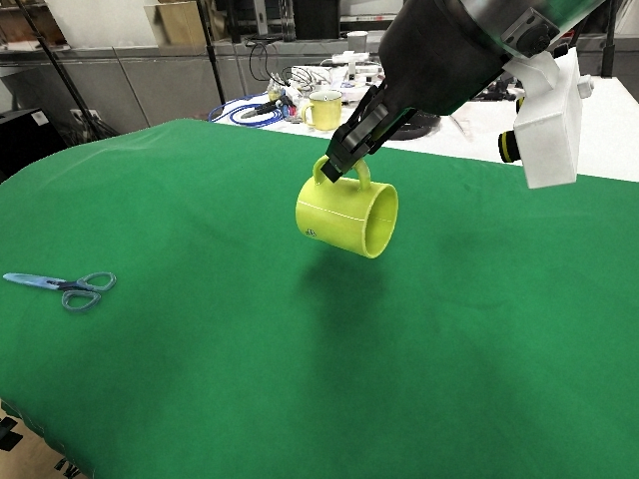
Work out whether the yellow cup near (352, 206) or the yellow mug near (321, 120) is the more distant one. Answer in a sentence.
I think the yellow mug.
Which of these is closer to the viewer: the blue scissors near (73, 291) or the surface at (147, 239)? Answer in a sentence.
The blue scissors near (73, 291) are the nearer one.
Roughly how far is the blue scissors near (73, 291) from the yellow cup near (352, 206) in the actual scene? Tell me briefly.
Close to 398 millimetres.
